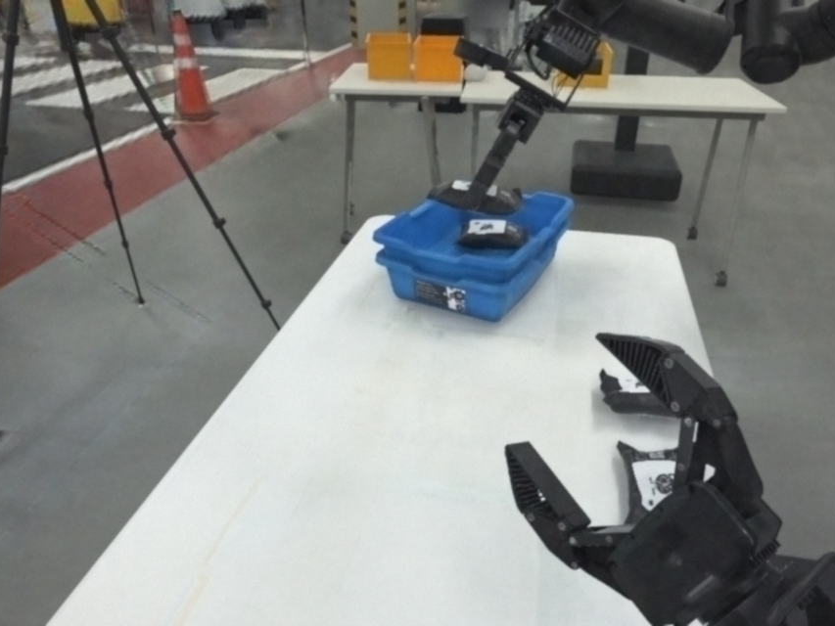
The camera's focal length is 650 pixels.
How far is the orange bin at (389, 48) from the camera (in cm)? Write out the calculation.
Real size ~ 17.8 cm
Edges: (367, 56), (410, 56)
Size in pixels = 410 - 367 = 43 px
Distance = focal length * real size / size in pixels = 650 * 17.8 / 43 = 269.1 cm
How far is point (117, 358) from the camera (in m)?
2.241
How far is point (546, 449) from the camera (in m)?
0.752
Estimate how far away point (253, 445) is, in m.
0.751
